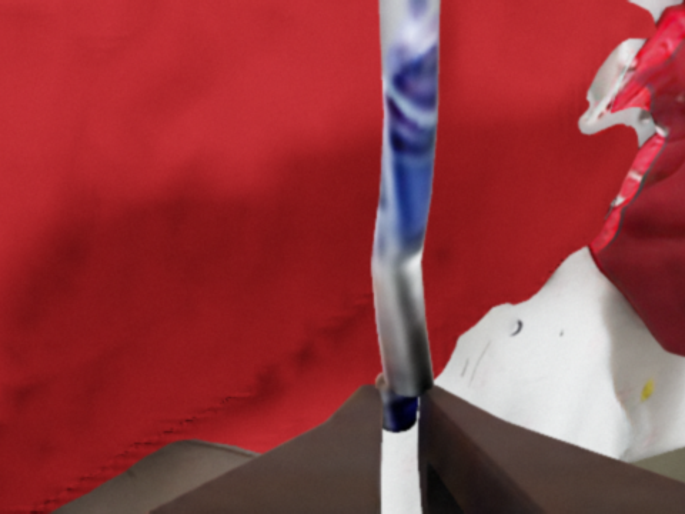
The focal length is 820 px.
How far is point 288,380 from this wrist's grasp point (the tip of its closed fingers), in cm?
13.1

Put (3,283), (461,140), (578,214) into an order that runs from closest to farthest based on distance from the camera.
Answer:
(3,283), (461,140), (578,214)

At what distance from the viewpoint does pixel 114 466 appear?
0.26m

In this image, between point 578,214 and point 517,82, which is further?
point 578,214

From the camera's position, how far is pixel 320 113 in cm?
23.2

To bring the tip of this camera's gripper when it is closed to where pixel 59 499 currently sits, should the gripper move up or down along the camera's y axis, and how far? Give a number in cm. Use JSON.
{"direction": "down", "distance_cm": 4.7}

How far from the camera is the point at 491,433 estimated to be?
0.316 feet

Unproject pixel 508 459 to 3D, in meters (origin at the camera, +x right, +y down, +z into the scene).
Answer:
(0.017, 0.021, 0.084)

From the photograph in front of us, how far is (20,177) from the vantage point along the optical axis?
20.2cm

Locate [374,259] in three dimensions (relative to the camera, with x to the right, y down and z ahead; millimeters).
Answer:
(5, 0, 119)

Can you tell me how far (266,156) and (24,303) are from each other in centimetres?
7.4

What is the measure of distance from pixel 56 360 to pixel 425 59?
15.5cm

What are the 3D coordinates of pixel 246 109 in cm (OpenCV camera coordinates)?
(-2.5, -3.9, 21.7)

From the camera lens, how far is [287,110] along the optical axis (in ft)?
0.74

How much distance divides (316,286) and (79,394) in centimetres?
7.6

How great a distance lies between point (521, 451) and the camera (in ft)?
0.28

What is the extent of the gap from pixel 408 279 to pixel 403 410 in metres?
0.03

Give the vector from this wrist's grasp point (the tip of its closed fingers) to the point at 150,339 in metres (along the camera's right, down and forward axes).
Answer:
(-0.064, -0.004, 0.094)

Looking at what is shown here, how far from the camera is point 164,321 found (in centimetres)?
23.5

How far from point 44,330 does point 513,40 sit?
0.17 meters

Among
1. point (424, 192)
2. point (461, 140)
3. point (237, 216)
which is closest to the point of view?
point (424, 192)

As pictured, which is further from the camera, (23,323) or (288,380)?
(288,380)

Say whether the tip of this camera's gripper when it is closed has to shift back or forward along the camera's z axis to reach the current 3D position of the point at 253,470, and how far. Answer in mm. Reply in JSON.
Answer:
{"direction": "back", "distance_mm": 62}

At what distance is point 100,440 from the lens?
0.24 meters

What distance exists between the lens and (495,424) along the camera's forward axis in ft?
0.33

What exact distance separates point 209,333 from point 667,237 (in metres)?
0.21
